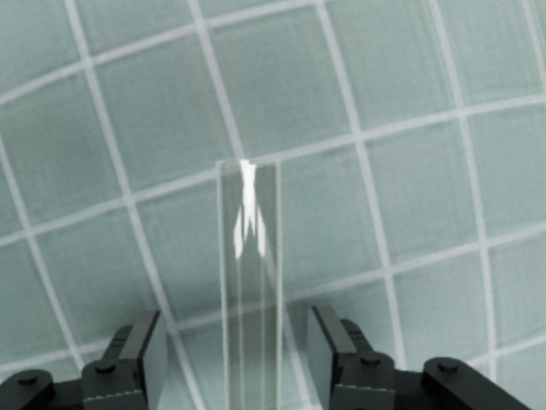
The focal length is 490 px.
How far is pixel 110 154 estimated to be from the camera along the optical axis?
15.0cm

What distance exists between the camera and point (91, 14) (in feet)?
0.468

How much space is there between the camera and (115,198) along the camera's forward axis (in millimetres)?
153

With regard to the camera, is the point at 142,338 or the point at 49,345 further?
the point at 49,345

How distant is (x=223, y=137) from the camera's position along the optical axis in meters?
0.153

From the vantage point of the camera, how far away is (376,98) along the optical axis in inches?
6.07

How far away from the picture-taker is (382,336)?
16.8 centimetres

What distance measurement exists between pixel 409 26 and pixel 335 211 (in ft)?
0.221

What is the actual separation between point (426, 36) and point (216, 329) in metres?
0.123

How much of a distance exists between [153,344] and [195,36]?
9.5cm

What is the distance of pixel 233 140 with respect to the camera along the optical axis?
0.153 meters

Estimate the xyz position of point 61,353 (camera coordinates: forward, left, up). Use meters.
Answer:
(0.160, 0.077, -0.053)

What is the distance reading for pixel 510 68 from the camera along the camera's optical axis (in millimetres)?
156

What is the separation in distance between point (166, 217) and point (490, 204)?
11.3 cm

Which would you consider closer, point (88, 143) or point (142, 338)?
point (142, 338)

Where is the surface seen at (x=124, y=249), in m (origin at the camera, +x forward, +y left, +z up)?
(0.156, 0.049, -0.014)

